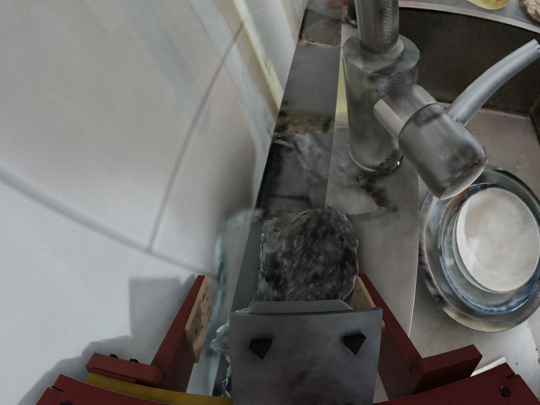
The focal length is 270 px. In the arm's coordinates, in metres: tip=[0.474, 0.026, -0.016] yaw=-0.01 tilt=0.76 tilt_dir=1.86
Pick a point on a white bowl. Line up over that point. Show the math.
White bowl: at (500, 239)
Where the gripper would land: (286, 297)
Offset right in the image ≈ 0.260 m
Offset up in the image ≈ 0.056 m
Image right, in the arm's axes = (cos(yaw), sin(yaw)) = (cos(-0.01), sin(-0.01)) = (1.000, -0.010)
Image up, in the arm's axes = (-sin(yaw), cos(yaw)) = (0.010, 1.000)
Move = offset right × image right + offset up × image up = 0.260 × (1.000, -0.010) + 0.056 × (0.010, 1.000) = (0.261, 0.053) m
Target = tip + move = (0.474, 0.026) + (0.261, 0.053) = (0.735, 0.079) m
Length of the move = √(0.261² + 0.053²) = 0.266 m
Lined up before moving (within 0.02 m)? 0.266 ≥ 0.02, so no
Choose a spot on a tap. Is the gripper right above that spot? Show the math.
Tap: at (379, 86)
Where the gripper would land: (286, 297)
Offset right in the image ≈ 0.063 m
Offset up in the image ≈ 0.092 m
Image right, in the arm's axes = (cos(yaw), sin(yaw)) = (cos(-0.01), sin(-0.01)) = (1.000, -0.010)
Image up, in the arm's axes = (-sin(yaw), cos(yaw)) = (0.010, 1.000)
Move = offset right × image right + offset up × image up = 0.063 × (1.000, -0.010) + 0.092 × (0.010, 1.000) = (0.064, 0.091) m
Target = tip + move = (0.474, 0.026) + (0.064, 0.091) = (0.538, 0.117) m
Length of the move = √(0.064² + 0.091²) = 0.111 m
Lined up (within 0.02 m)? 0.111 ≥ 0.02, so no
